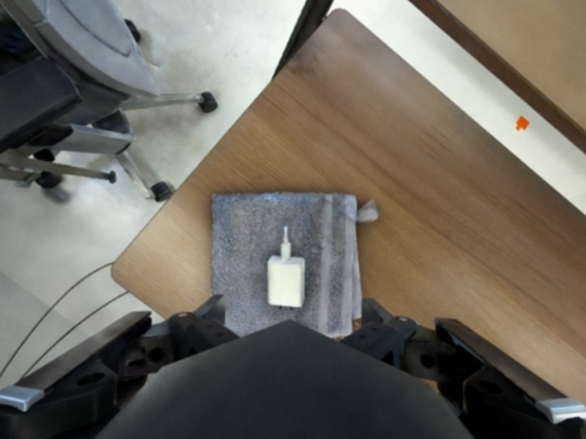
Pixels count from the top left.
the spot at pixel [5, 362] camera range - 37.4 in
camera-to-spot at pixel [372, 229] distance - 13.0 in
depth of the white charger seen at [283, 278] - 10.6 in
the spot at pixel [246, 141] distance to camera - 12.2 in
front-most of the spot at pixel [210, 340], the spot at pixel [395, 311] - The spot at pixel [210, 340]
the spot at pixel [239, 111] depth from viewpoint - 39.1 in
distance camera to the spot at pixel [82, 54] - 15.3 in
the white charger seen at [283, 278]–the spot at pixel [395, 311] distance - 6.6 in
